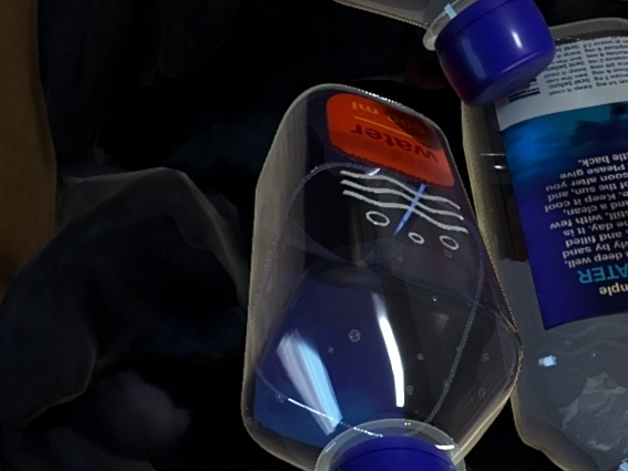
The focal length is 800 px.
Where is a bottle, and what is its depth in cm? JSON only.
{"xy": [353, 217], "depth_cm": 20.1}
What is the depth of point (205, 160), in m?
0.309
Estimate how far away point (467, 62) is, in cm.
22.7
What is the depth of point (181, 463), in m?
0.302
